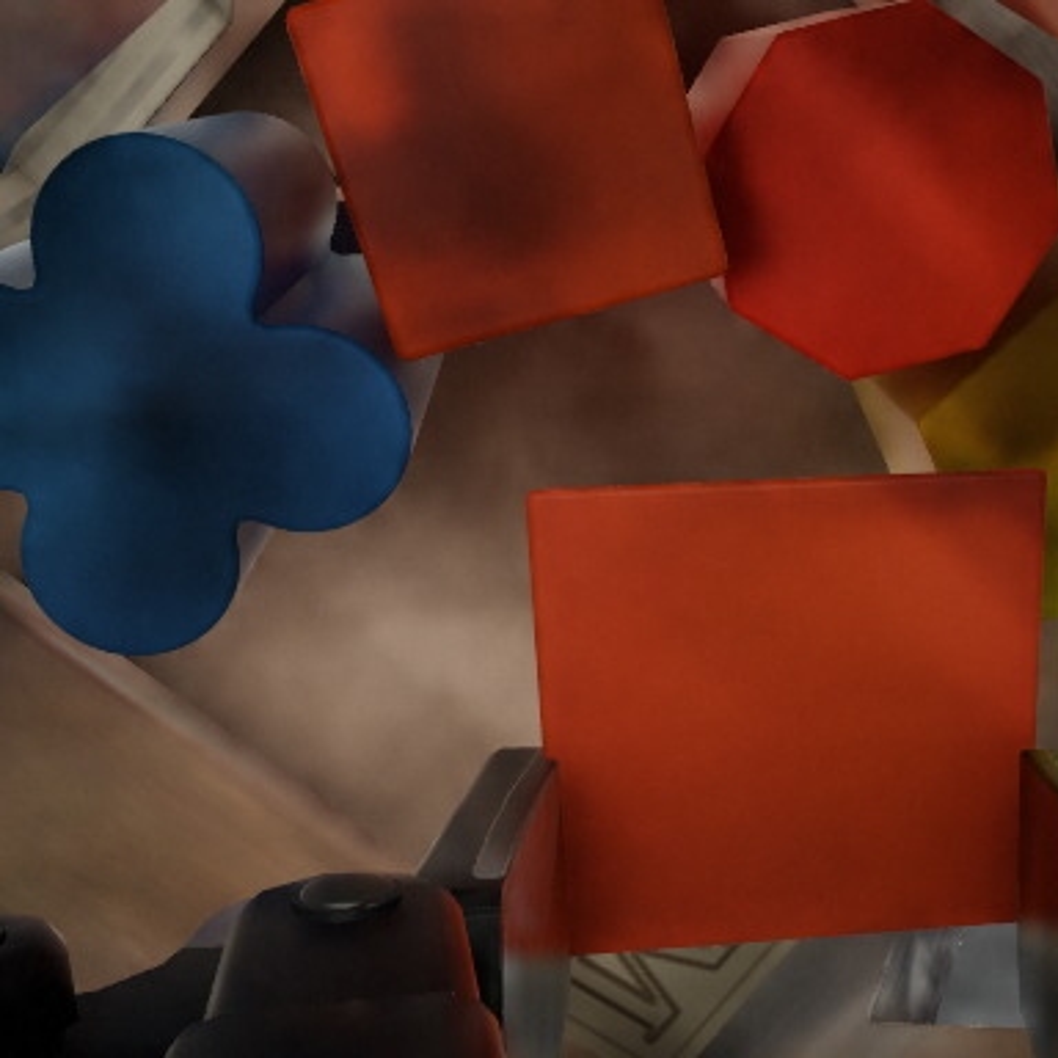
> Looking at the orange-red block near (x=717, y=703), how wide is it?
The physical width of the orange-red block near (x=717, y=703) comes out to 3.9 cm.
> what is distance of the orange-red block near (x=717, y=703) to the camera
The camera is separated from the orange-red block near (x=717, y=703) by 11.3 cm.
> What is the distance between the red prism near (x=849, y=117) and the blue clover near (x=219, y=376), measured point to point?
Between the red prism near (x=849, y=117) and the blue clover near (x=219, y=376), the distance is 5.9 cm.
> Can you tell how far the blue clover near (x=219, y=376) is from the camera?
The distance between the camera and the blue clover near (x=219, y=376) comes out to 11.5 cm.
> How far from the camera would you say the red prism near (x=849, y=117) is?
From where the picture was taken, the red prism near (x=849, y=117) is about 12.9 cm away.
